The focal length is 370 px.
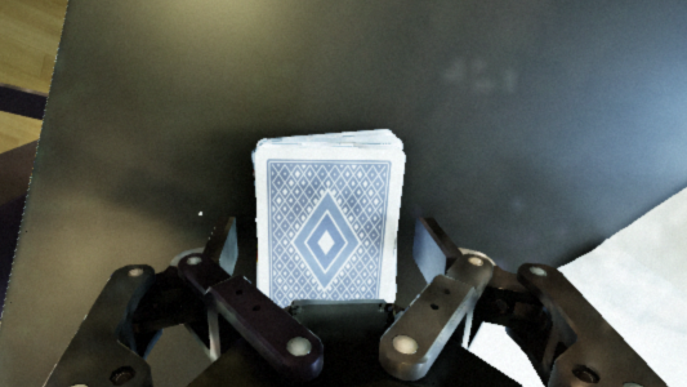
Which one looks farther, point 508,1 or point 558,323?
point 508,1

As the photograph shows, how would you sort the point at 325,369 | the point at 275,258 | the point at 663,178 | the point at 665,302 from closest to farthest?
the point at 325,369, the point at 275,258, the point at 663,178, the point at 665,302

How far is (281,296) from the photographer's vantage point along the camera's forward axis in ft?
0.595

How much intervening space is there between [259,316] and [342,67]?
107 mm

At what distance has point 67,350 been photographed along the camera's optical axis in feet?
0.288

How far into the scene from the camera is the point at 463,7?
0.513ft

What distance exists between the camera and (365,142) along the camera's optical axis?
165 millimetres

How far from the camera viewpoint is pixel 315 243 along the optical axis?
17.2cm

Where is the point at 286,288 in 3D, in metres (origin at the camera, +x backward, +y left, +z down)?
(-0.180, 0.029, 0.045)

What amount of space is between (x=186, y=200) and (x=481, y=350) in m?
0.180

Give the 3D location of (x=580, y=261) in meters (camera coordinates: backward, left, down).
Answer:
(-0.208, -0.117, 0.033)

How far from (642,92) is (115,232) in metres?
0.252

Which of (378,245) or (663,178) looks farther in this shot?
(663,178)

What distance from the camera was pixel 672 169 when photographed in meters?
0.197

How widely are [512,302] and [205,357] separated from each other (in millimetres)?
164

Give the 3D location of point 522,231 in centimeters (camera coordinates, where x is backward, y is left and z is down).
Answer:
(-20.1, -8.7, 1.8)

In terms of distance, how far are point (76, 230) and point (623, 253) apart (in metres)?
0.274

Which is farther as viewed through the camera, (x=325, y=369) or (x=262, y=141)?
(x=262, y=141)

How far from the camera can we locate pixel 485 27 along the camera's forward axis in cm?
16.1

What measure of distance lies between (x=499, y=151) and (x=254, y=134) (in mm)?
113

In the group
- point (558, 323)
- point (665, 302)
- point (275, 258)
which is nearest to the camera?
point (558, 323)

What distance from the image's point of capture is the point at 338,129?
16.9cm

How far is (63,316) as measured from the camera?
0.190 m
